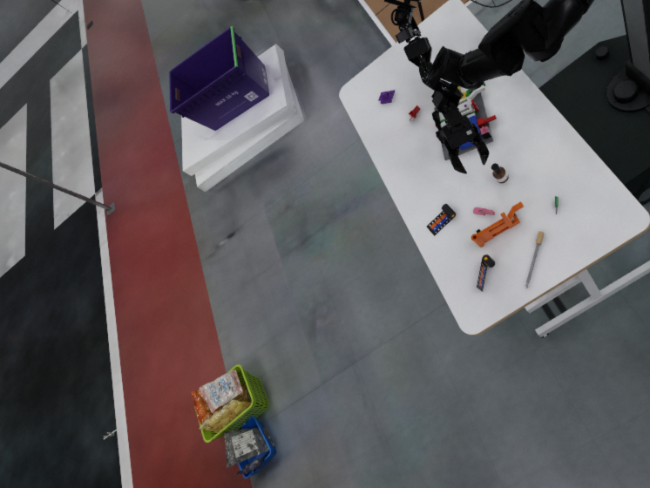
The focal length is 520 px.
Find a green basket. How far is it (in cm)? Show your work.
Pixel: (227, 414)
Edges: (214, 380), (241, 425)
Size in the image = sqrt((241 - 214)**2 + (425 - 380)**2) = 52 px
Real size ~ 28.1 cm
Distance from the camera = focal length * real size / size in the image = 520 * 28.1 / 52 = 281.0 cm
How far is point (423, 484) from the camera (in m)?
2.184
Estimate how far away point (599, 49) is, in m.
2.119
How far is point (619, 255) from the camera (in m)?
2.129
